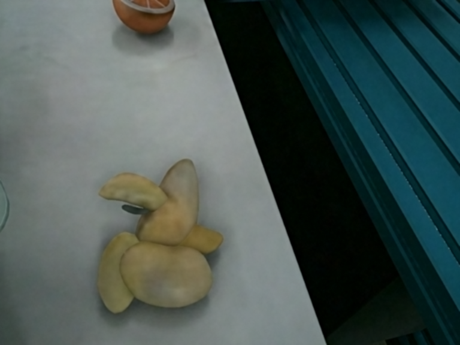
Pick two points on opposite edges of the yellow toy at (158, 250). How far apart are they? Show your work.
Real size ≈ 6.9 cm
Edge pixels: (152, 180), (164, 307)
Apparent size = √((164 - 152)² + (307 - 180)²) = 128 px
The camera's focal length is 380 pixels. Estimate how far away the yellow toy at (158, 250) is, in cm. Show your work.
Distance = focal length × real size / apparent size = 380 × 6.9 / 128 = 20.5 cm
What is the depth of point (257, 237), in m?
0.249
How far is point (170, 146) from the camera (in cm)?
29.0
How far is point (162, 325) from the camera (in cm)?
21.1
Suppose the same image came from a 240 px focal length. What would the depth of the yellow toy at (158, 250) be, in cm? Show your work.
Distance = focal length × real size / apparent size = 240 × 6.9 / 128 = 12.9 cm
